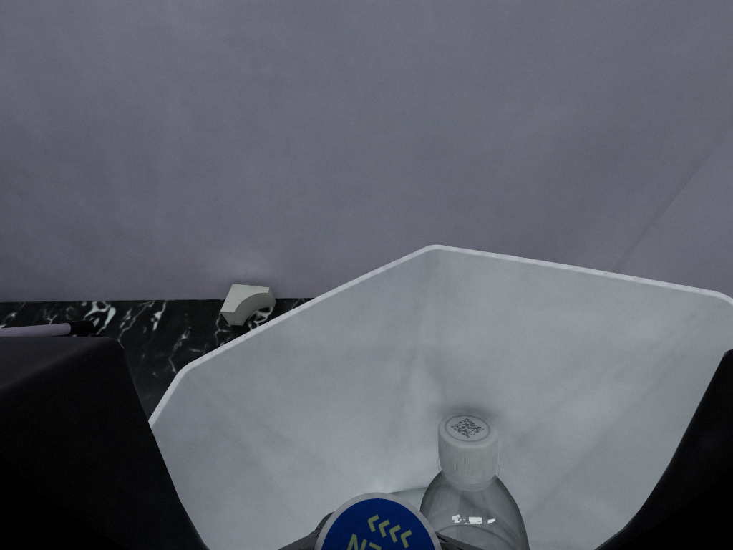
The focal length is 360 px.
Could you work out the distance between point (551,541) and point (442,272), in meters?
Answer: I get 0.240m.
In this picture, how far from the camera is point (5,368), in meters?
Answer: Approximately 0.019m.
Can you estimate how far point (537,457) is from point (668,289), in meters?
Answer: Around 0.147m, point to point.
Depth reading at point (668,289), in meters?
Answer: I'd say 0.110m.
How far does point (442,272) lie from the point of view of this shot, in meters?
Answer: Roughly 0.132m from the viewpoint.
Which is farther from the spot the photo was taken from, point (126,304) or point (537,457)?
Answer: Point (126,304), it's more distant.
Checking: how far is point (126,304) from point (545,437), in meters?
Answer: approx 0.500m
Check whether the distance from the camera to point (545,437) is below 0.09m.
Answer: no
